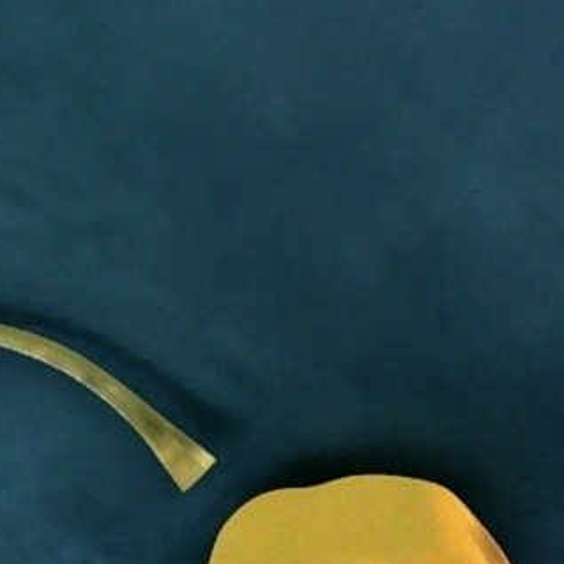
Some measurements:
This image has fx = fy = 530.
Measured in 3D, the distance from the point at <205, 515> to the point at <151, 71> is 10 centimetres.
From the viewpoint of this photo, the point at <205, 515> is 14 centimetres away.
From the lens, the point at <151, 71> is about 10 centimetres away.
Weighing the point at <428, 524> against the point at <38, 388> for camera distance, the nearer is the point at <428, 524>.
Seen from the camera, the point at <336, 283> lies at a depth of 11 centimetres.
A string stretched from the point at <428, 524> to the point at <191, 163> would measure 8 centimetres.
